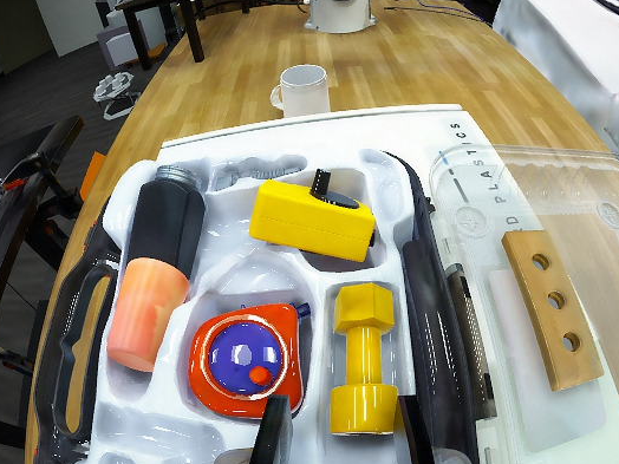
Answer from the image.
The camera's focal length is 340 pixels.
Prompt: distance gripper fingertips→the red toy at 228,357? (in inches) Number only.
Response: 2.2

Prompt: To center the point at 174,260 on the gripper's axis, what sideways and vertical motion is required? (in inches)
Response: 3.7 left, then 1.4 up

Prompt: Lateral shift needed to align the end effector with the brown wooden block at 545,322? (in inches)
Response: 4.9 right

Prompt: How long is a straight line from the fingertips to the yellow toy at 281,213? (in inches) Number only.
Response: 3.8

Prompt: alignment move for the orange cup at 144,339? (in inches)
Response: 3.8 left, then 0.3 up

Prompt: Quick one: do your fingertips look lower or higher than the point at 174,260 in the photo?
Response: lower

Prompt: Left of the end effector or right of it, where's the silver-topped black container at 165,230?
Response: left

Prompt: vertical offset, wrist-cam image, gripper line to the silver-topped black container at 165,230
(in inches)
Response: 2.0 up

